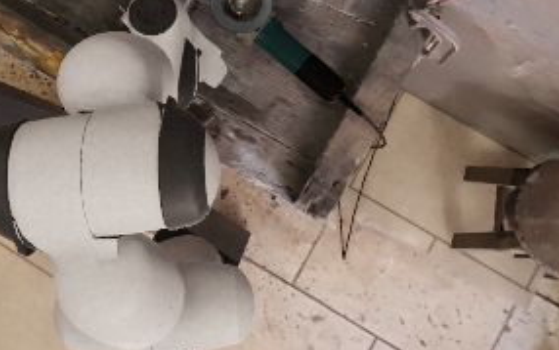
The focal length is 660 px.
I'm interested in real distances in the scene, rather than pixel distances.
Checking: how far is the spot at pixel <206, 73> from the spot at pixel <28, 73>? Round it.
=> 4 feet
How far away from the viewer does the spot at pixel <432, 161> sit? Round it.
=> 7 feet
At what distance from the camera does the spot at pixel <556, 347> appear? Round it.
=> 7 feet
